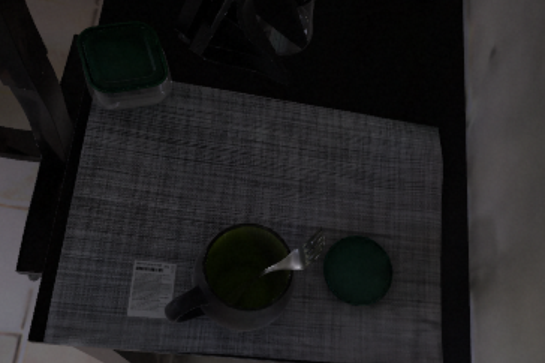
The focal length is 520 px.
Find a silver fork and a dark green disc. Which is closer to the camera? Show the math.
Silver fork: pixel (297, 260), depth ≈ 49.9 cm
Dark green disc: pixel (355, 258), depth ≈ 63.9 cm
Comparison: 49.9 < 63.9
Closer: silver fork
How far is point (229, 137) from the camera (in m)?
0.646
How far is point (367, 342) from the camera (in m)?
0.615
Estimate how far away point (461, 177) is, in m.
0.713
